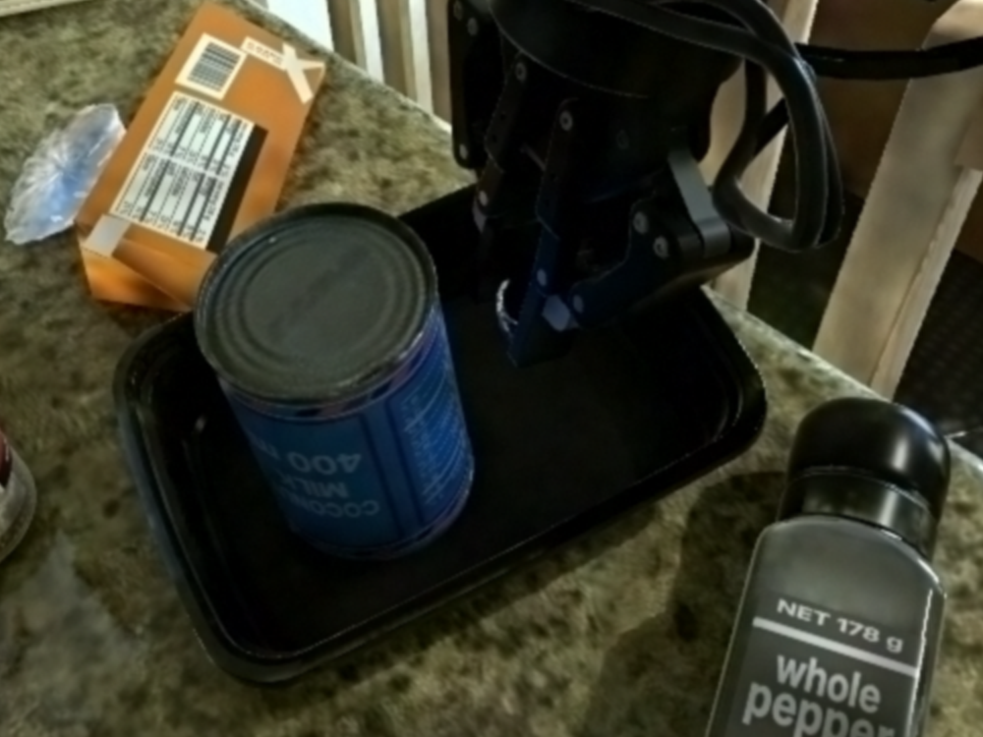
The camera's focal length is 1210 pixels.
the blue container width (real) ... 7.0 cm
the blue container longest visible dimension ... 13.0 cm
measured depth of the blue container ... 35.5 cm
